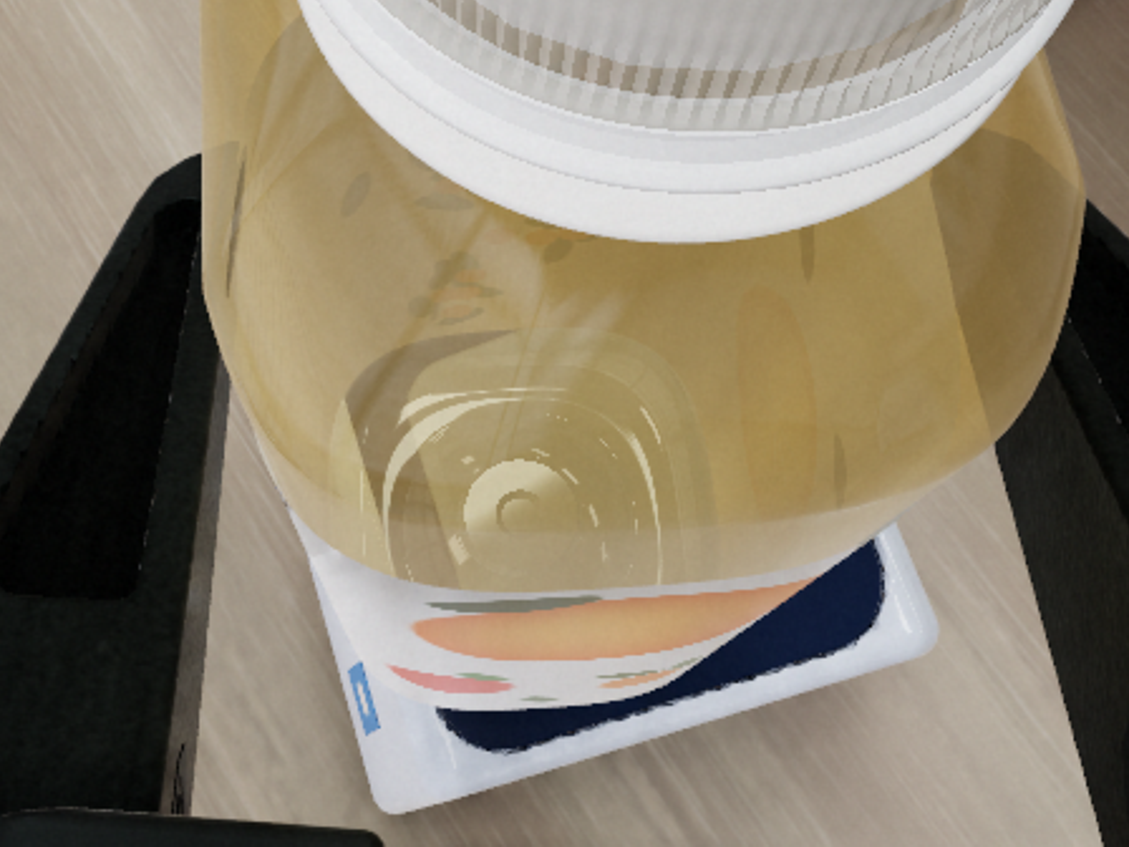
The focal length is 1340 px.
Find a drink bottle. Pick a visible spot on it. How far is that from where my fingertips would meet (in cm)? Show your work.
Where the fingertips would meet: pixel (575, 169), depth ≈ 12.2 cm
Drink bottle: pixel (389, 306), depth ≈ 7.8 cm
Ahead = object depth − fingertip depth = 7.8 − 12.2 = -4.4 cm
Right of the fingertips ≈ -1.7 cm
Down from the fingertips ≈ 1.4 cm
Distance = √(ahead² + right² + down²) = √((-4.4)² + (-1.7)² + 1.4²) = 4.9 cm
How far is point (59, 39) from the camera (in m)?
0.360
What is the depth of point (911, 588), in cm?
23.0
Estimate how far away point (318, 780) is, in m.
0.297
